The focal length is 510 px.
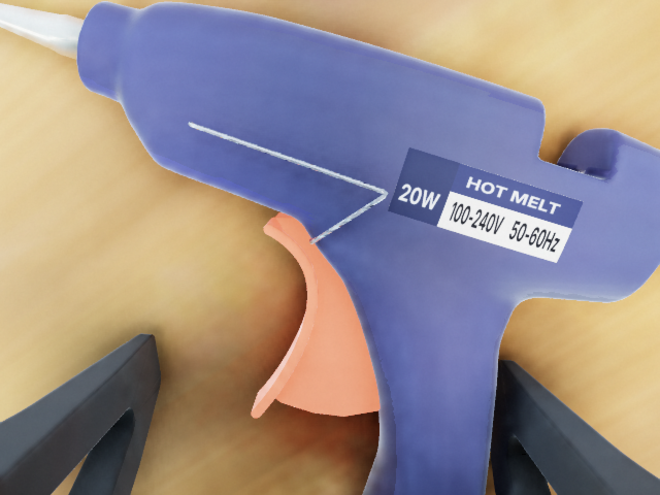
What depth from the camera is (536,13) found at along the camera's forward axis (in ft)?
0.313

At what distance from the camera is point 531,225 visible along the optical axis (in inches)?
3.09

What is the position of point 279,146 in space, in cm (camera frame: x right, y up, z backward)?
(-0.8, 1.5, -7.8)

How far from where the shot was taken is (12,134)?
0.103 meters

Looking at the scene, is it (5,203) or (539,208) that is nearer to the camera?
(539,208)

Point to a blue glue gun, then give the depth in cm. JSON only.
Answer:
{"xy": [347, 151], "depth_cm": 7.7}

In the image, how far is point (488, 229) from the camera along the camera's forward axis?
0.079 meters

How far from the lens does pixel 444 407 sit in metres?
0.088

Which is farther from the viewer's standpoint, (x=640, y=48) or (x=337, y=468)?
(x=337, y=468)

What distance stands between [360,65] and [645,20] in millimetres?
59

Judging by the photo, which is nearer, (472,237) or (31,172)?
(472,237)

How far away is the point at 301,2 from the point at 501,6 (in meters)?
0.037

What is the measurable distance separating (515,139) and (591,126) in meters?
0.033

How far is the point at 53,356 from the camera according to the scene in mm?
113

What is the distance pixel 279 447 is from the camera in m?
0.116

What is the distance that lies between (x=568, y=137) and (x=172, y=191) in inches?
3.13

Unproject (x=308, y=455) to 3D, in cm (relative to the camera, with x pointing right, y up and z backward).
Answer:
(-0.5, -4.7, -11.6)

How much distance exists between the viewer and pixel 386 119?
7.6 cm
